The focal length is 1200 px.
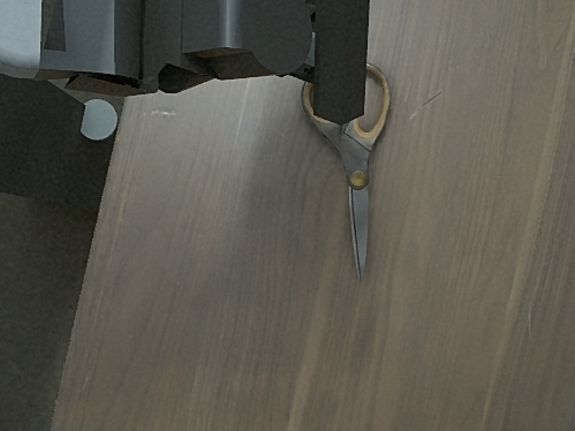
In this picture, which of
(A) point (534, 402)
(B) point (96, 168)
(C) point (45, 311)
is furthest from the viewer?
(C) point (45, 311)

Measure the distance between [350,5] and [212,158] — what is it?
36.9 cm

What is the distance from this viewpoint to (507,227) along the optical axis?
3.636 ft

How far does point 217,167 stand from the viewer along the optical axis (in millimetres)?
1117

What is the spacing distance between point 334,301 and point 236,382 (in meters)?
0.118

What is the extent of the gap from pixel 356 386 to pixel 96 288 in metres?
0.258

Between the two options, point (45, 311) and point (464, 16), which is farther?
point (45, 311)

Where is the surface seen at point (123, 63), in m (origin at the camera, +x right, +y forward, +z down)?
(-0.101, 0.745, -0.093)

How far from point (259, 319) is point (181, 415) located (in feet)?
0.376

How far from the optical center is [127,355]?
1.113 m

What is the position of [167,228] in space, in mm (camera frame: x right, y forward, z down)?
(-111, 1116, 12)

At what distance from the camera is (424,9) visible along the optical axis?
111.7 centimetres

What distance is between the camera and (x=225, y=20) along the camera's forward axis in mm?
724

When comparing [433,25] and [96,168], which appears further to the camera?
[96,168]

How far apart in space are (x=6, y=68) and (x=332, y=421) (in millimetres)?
508

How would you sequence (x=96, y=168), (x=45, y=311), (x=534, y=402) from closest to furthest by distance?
(x=534, y=402), (x=96, y=168), (x=45, y=311)

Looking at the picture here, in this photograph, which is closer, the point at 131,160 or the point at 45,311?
the point at 131,160

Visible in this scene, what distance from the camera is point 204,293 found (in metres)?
1.113

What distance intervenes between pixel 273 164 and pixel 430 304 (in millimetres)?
195

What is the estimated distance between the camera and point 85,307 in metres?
1.115

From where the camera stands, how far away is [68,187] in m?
1.653

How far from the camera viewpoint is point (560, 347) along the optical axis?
3.619 feet

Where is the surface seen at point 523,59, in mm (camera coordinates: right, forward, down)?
(220, 1113, -145)
